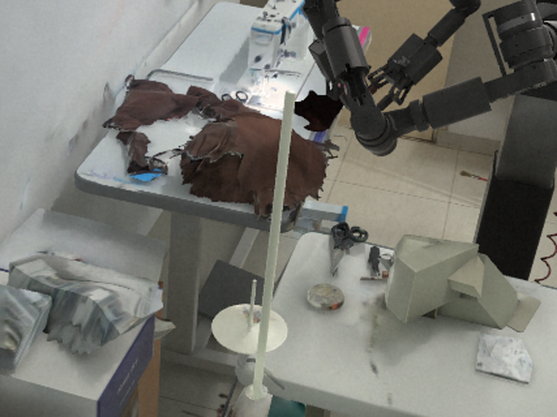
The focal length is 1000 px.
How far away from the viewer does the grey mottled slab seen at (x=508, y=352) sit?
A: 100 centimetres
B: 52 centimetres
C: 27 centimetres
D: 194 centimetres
D
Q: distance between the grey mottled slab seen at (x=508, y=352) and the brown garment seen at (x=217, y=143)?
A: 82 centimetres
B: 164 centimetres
A
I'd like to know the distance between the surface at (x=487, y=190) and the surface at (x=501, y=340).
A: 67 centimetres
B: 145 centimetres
A
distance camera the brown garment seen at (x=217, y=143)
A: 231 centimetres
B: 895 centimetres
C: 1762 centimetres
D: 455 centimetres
A
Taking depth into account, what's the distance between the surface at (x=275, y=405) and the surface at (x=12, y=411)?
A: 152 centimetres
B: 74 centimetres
B
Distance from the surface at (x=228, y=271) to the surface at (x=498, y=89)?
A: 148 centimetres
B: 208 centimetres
A
